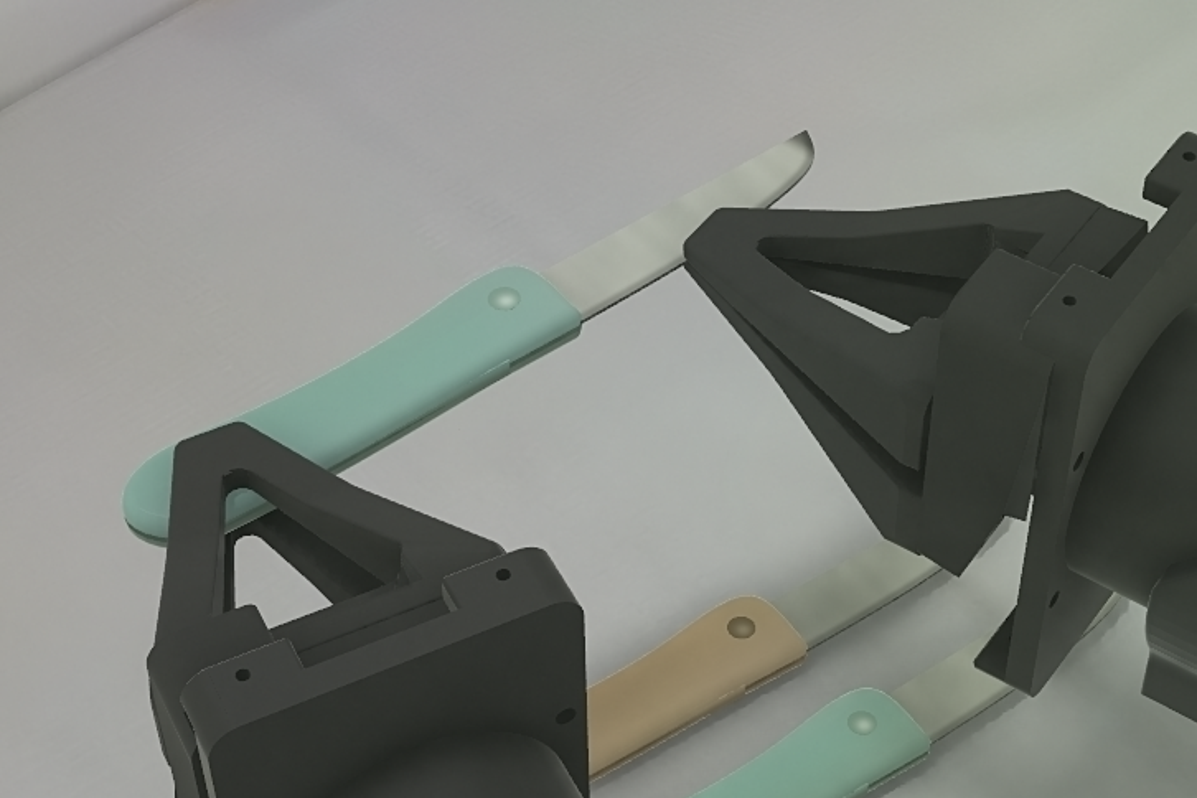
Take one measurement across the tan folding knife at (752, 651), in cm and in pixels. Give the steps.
Physical span ≈ 2.2 cm
Edges: (724, 602), (768, 680)
Span in the image = √((768 - 724)² + (680 - 602)²) = 90 px
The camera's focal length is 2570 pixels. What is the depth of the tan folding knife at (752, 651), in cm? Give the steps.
Depth = focal length · physical span / span in the image = 2570 · 2.2 / 90 = 62.8 cm
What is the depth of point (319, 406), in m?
0.506
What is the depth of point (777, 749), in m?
0.585
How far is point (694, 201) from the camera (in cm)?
54.5
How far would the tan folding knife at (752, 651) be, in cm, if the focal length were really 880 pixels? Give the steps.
Depth = focal length · physical span / span in the image = 880 · 2.2 / 90 = 21.5 cm
